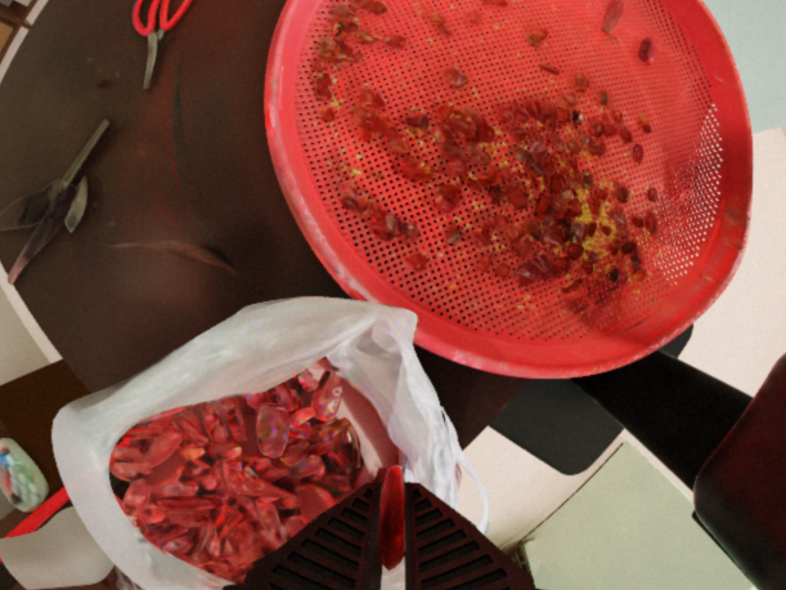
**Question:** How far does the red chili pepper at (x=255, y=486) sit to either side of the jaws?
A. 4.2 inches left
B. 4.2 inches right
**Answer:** A

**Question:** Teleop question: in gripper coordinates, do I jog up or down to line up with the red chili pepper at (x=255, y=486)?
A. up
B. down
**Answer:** B

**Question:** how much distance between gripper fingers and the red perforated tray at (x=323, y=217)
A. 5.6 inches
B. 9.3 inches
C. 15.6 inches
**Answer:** B

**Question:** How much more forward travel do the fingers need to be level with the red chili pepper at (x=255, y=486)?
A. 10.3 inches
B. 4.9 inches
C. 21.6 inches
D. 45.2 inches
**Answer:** B

